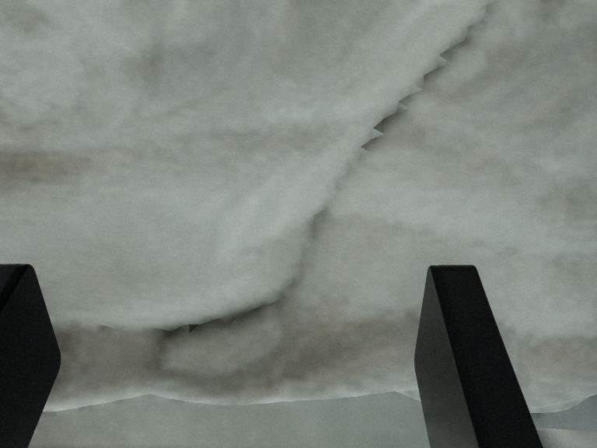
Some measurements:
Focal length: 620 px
How far off are the gripper fingertips from the point at 431,212, in millimeters? Number only. -> 48
Forward gap along the tool axis between gripper tips and the point at 30,182, in millimeters? Number only. -> 36
In this wrist-cam shot, is the point at 30,182 on the left or the right side of the fingers? -> left
Sideways adjustment for the point at 217,332, in millimeters? Number only. Count right as positive. -> -11
If I'm looking through this camera, how far away is the point at 217,332, in millimeters? Number only. -> 156
